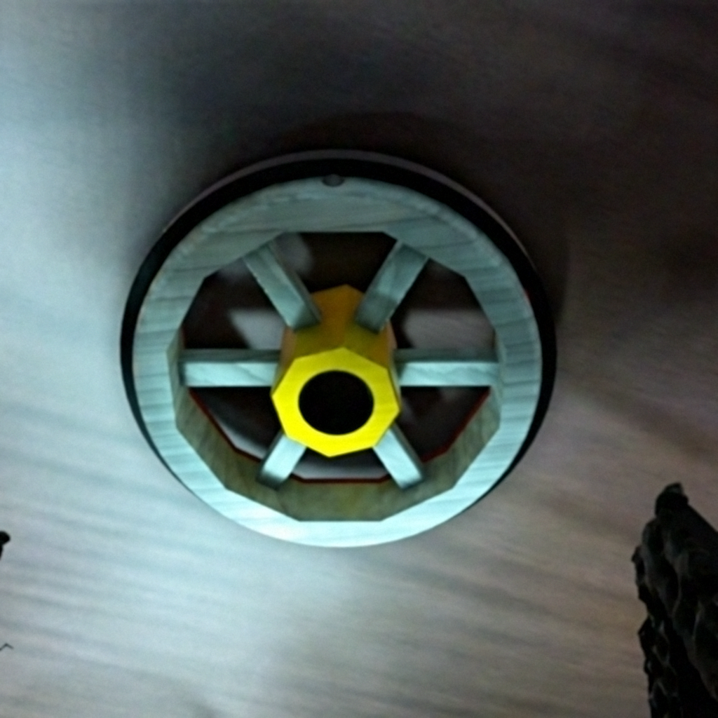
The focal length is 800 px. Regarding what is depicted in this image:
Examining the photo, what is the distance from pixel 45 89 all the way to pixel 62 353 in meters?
0.047

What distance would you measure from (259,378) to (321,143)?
0.131 ft

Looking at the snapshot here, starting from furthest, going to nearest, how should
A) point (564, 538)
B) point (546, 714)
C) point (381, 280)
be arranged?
point (546, 714)
point (564, 538)
point (381, 280)

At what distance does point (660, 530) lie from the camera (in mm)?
104

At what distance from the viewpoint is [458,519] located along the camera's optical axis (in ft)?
0.544

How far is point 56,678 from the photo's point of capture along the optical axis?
188 mm

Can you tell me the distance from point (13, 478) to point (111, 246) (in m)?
0.056

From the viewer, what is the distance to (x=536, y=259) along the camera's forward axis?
0.139 meters

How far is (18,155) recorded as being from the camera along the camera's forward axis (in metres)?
0.132

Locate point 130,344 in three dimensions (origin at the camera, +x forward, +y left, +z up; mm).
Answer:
(130, 37, 2)

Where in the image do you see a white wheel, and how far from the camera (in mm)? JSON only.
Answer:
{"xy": [329, 348], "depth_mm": 120}

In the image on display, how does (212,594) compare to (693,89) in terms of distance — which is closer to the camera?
(693,89)

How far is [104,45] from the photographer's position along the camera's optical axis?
12.4cm

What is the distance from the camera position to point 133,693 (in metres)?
0.191

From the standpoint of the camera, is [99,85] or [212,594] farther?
[212,594]

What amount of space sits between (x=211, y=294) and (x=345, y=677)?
0.327 ft

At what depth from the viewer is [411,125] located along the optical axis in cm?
12.9

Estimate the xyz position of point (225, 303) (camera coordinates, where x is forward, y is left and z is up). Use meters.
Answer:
(0.144, 0.024, 0.010)
